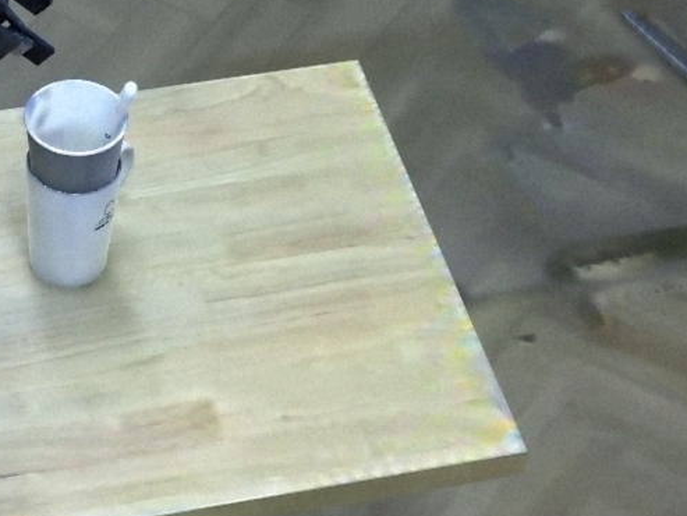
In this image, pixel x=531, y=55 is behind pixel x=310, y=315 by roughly 1.27 metres.
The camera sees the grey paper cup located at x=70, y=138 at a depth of 3.39 metres.
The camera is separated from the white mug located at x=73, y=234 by 3.37 metres.
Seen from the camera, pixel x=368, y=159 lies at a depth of 3.58 metres.
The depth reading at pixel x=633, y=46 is 4.73 metres.
